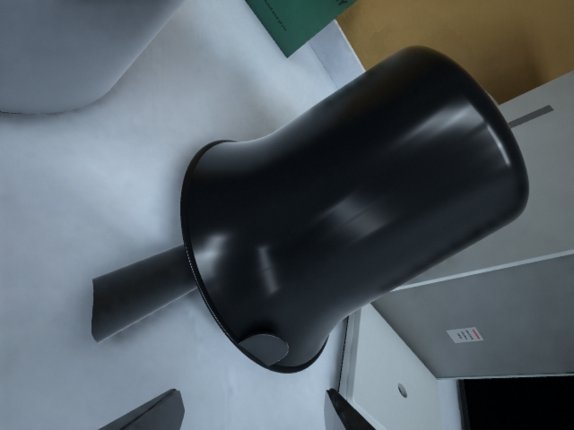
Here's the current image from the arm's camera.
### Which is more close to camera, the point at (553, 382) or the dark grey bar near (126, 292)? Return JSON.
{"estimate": "dark grey bar near (126, 292)"}

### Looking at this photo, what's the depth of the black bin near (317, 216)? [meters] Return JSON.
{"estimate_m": 0.160}

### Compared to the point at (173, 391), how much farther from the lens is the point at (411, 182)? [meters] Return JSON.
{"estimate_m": 0.059}

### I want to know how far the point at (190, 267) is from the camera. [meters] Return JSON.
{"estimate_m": 0.158}

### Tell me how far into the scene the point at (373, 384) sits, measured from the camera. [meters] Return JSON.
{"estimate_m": 0.261}

